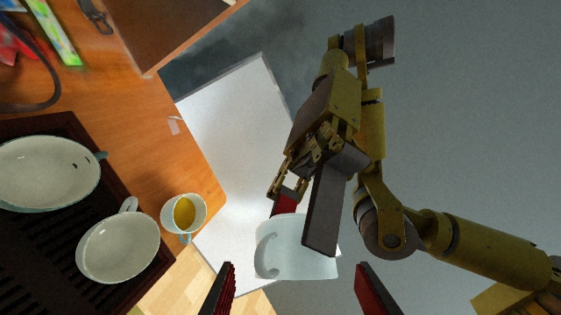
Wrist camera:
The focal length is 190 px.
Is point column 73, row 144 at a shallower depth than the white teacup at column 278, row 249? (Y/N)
N

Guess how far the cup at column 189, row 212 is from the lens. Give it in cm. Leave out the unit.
32.4

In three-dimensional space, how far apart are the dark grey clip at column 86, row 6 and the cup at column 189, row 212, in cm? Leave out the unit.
34.6

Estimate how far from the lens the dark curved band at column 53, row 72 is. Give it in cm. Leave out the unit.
20.7

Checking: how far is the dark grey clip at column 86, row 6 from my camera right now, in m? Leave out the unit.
0.274

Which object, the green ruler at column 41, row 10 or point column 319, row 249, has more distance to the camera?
green ruler at column 41, row 10

